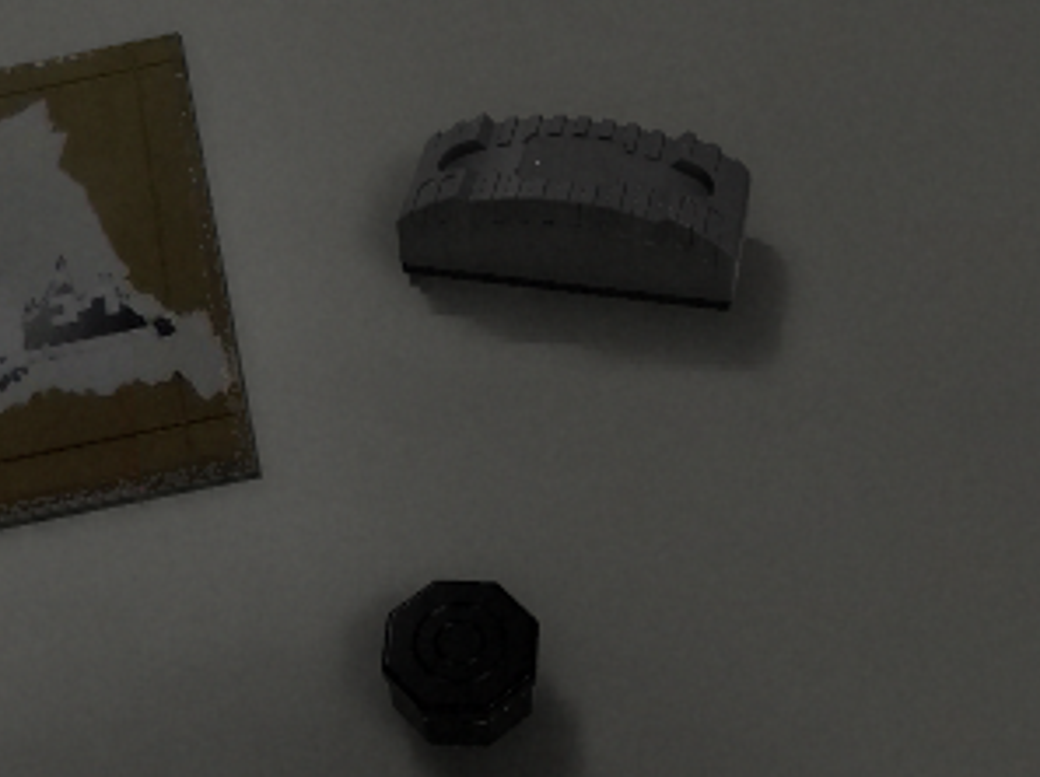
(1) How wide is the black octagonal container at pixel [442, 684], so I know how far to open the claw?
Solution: 0.050 metres
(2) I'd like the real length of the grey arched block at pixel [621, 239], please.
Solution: 0.136 metres
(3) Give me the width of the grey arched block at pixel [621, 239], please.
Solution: 0.071 metres
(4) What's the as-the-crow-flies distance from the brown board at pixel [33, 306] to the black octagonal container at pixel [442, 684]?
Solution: 0.275 metres
